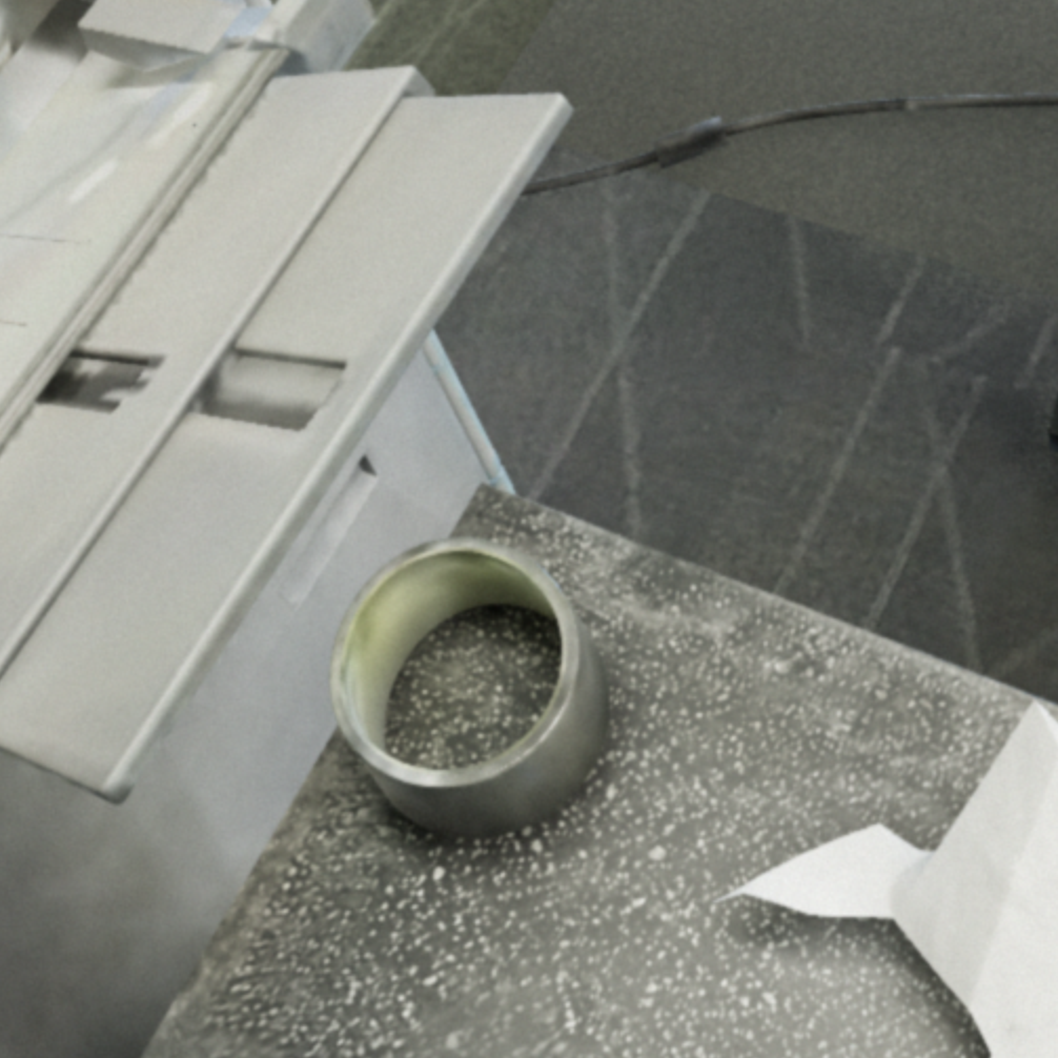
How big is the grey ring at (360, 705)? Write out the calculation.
Actual span ≈ 9.7 cm
Edge pixels: (386, 563), (552, 813)
Span in the image = √((552 - 386)² + (813 - 563)²) = 300 px
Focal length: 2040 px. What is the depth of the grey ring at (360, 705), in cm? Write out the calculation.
Distance = focal length · actual span / span in the image = 2040 · 9.7 / 300 = 66.0 cm
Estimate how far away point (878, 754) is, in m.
0.658
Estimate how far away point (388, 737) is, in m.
0.692
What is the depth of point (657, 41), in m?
1.997
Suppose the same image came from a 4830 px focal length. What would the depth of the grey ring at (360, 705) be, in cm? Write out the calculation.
Distance = focal length · actual span / span in the image = 4830 · 9.7 / 300 = 156.2 cm
